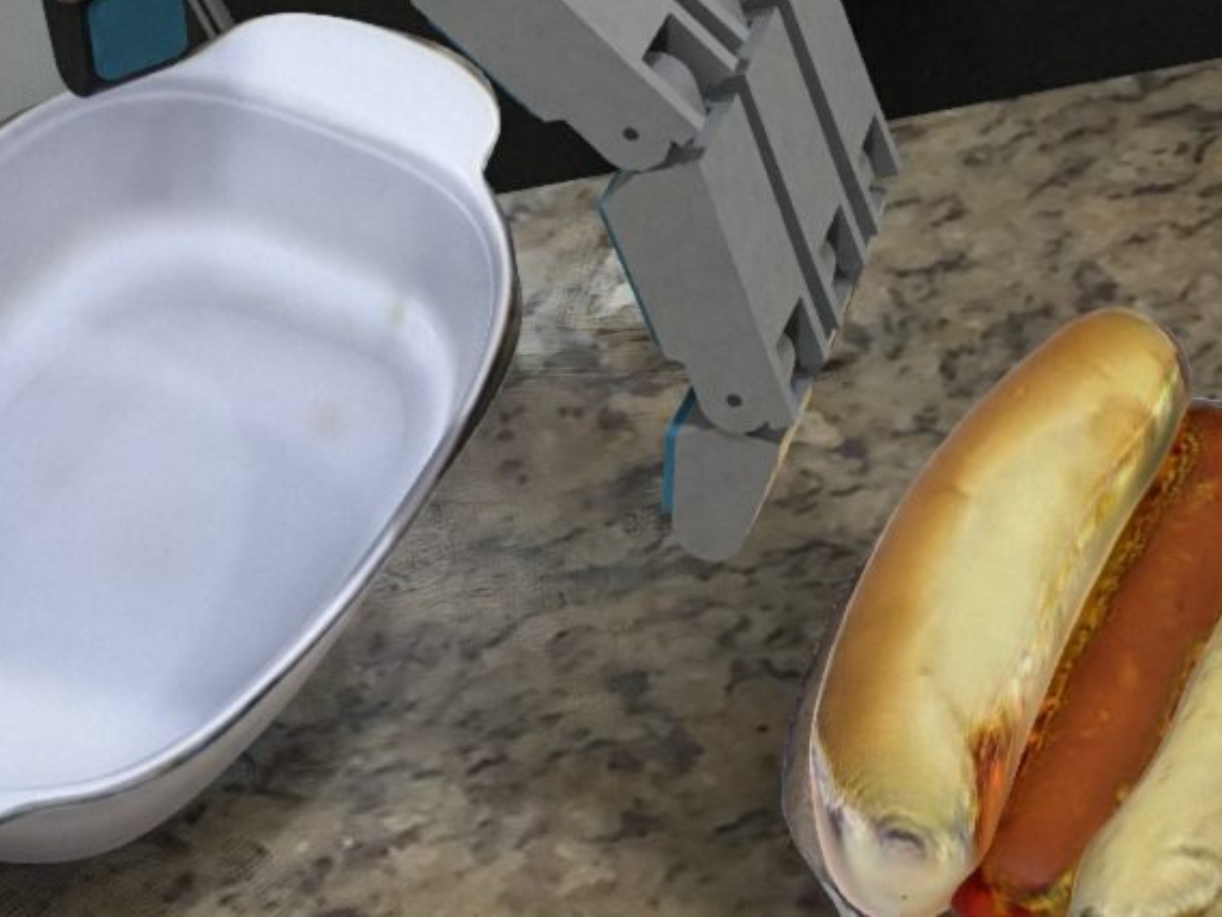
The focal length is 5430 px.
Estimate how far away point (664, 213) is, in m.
0.979
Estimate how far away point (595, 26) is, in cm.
96.4
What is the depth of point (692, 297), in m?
0.986
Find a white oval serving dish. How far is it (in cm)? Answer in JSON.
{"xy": [9, 437], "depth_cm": 121.3}
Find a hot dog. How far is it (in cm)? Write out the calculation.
Position in the image: (922, 666)
Endpoints: (820, 881), (1161, 322)
Size in pixels = sqrt((1161 - 820)^2 + (881 - 322)^2) = 655 px
Actual size ≈ 14.0 cm
Depth = focal length * actual size / size in pixels = 5430 * 14.0 / 655 = 116.1 cm
